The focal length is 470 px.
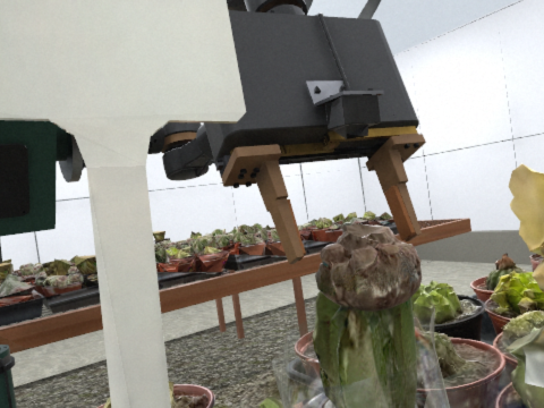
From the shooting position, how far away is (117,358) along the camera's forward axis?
10.7 cm

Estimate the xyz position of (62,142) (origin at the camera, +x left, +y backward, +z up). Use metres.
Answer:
(0.349, -0.814, 0.104)

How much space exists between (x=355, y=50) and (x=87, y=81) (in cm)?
24.0

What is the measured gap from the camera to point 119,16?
0.123 metres

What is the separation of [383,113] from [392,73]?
1.52 inches

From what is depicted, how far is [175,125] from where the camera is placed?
0.917 metres

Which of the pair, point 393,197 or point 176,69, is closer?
point 176,69

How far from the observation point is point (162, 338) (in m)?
0.111

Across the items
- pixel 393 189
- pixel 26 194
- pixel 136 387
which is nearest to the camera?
pixel 136 387

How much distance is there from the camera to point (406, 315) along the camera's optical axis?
11.04 inches

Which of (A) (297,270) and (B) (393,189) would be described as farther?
(A) (297,270)

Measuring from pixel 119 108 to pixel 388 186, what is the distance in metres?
0.227

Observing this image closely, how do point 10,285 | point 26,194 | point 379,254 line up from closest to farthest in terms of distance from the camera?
point 379,254 < point 26,194 < point 10,285

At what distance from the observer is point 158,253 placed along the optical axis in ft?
4.622

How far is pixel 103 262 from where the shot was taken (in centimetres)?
10.9

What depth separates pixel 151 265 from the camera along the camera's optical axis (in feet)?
0.368

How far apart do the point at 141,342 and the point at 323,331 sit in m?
0.208

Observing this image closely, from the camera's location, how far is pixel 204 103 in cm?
12.5

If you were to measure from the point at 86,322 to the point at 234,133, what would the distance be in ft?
3.650

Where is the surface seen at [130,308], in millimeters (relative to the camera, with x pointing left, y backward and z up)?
(32, -109, -24)

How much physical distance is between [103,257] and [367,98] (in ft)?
0.624

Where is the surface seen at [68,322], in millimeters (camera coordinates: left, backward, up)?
(503, -1204, -294)

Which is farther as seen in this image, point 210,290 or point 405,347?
point 210,290
